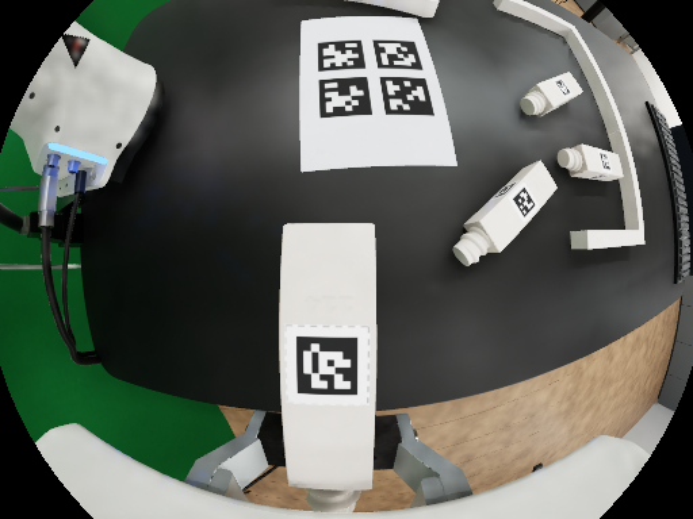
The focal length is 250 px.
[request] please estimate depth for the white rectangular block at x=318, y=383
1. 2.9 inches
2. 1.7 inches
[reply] 1
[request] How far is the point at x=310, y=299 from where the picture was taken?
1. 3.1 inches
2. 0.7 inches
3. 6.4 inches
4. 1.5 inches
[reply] 1
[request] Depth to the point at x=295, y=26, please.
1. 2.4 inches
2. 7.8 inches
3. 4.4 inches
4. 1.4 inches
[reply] 2
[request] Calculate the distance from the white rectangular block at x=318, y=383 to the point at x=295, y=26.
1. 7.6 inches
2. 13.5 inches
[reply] 2
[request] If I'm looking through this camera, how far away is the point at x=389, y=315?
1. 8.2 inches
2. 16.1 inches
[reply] 1
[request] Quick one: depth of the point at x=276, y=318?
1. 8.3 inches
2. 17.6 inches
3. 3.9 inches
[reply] 1
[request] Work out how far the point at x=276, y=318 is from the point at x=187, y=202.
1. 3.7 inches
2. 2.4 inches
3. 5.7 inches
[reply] 3
